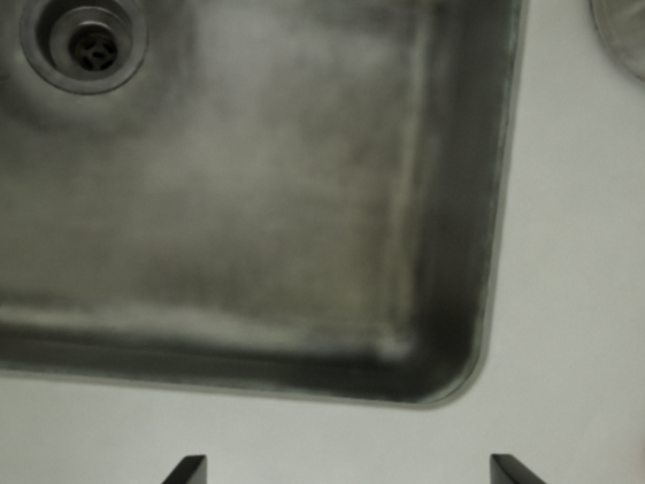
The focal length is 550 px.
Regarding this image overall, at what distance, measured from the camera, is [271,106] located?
535mm

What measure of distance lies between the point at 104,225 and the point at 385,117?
0.29 metres

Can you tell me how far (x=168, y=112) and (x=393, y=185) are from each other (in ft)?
0.76

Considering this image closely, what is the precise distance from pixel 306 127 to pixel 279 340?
210 mm

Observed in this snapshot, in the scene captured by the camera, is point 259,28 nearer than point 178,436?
No

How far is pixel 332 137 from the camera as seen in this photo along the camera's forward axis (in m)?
0.55

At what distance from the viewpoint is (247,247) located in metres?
0.53

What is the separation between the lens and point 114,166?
0.51 m

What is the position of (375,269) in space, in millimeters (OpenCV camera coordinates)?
(53, 28, 550)

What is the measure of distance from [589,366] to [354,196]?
0.837ft

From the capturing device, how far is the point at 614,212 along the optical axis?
44.9 centimetres

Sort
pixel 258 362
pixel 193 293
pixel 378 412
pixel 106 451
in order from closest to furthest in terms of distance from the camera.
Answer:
pixel 106 451 → pixel 378 412 → pixel 258 362 → pixel 193 293

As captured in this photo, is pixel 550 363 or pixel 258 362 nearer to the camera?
pixel 550 363

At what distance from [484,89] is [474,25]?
77mm

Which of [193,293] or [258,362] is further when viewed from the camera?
[193,293]

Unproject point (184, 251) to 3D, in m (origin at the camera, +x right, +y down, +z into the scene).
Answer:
(-0.131, 0.009, 0.515)

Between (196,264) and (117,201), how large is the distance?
9.3cm

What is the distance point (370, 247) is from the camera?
55.0 cm

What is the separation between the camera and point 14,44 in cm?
49.7

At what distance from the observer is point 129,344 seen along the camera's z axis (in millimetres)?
477

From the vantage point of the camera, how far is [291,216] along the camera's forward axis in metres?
0.54

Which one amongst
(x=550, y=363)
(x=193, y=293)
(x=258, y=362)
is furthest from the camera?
(x=193, y=293)

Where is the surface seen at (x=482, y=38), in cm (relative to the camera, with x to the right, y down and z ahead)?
(14.2, -18.1, 48.7)
